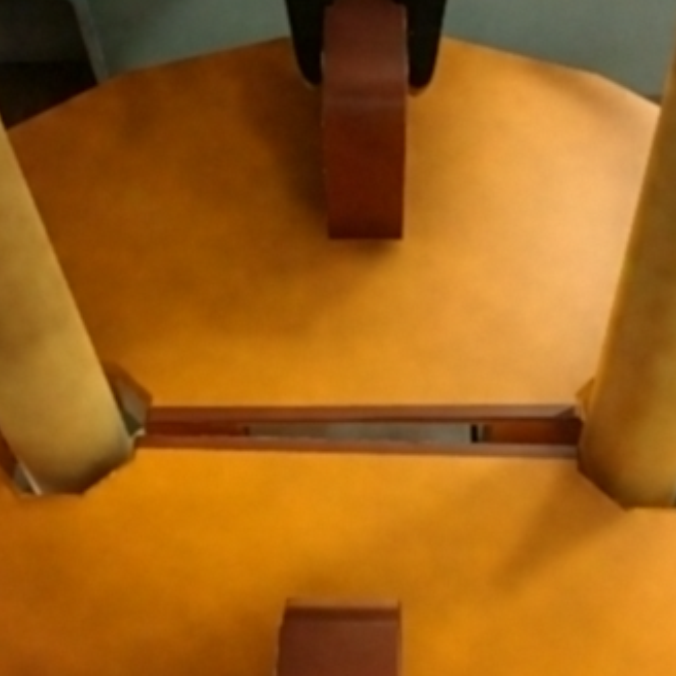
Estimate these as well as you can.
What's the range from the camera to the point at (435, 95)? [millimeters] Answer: 162mm
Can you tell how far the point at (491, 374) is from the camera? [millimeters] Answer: 133mm
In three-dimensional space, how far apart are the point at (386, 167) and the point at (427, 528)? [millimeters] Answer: 44mm
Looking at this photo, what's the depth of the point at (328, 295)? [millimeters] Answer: 141mm
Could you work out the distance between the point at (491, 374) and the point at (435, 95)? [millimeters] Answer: 50mm
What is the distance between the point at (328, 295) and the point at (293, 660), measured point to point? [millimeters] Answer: 61mm
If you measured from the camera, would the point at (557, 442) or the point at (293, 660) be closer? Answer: the point at (293, 660)
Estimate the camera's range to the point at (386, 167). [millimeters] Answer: 135mm
